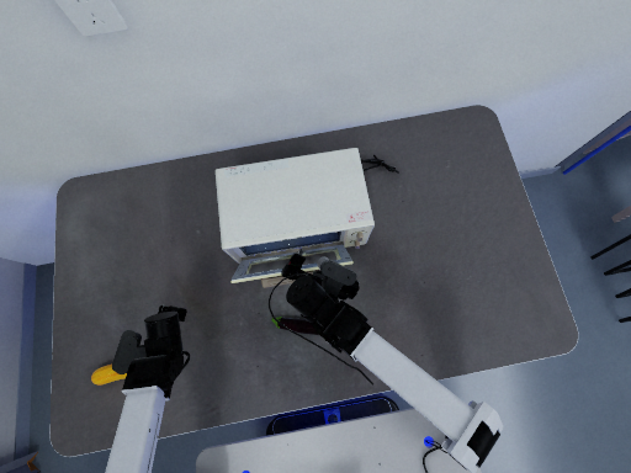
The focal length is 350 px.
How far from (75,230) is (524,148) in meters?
1.75

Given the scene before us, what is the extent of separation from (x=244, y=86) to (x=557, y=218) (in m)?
1.72

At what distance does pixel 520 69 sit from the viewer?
39.76 inches

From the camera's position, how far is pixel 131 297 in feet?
3.24

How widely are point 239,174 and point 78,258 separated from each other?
574 millimetres

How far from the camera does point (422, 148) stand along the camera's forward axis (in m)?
1.10

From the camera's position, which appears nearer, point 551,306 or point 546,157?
point 551,306

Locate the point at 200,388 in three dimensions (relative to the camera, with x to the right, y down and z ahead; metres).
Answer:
(-0.301, 0.398, 0.919)

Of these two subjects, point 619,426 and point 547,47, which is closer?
point 547,47

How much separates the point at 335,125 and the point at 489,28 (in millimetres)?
463

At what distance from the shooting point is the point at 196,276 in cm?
100.1

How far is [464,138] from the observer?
110.3 centimetres

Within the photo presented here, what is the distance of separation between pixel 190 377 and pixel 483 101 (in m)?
1.21

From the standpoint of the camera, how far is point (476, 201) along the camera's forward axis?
1044 mm

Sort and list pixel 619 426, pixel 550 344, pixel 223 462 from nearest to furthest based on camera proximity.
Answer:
pixel 223 462 → pixel 550 344 → pixel 619 426

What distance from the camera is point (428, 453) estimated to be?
84.9 cm

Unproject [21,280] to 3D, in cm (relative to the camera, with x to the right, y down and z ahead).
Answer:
(-142.0, 21.1, 169.8)

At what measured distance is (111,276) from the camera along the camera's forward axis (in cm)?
100.7

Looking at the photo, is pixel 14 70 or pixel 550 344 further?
pixel 550 344

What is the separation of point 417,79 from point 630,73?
30.10 inches

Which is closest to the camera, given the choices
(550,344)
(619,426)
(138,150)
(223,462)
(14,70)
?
(14,70)

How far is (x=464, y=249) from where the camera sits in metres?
1.00

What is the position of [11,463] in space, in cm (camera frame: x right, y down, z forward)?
(-121.9, 91.3, 141.1)
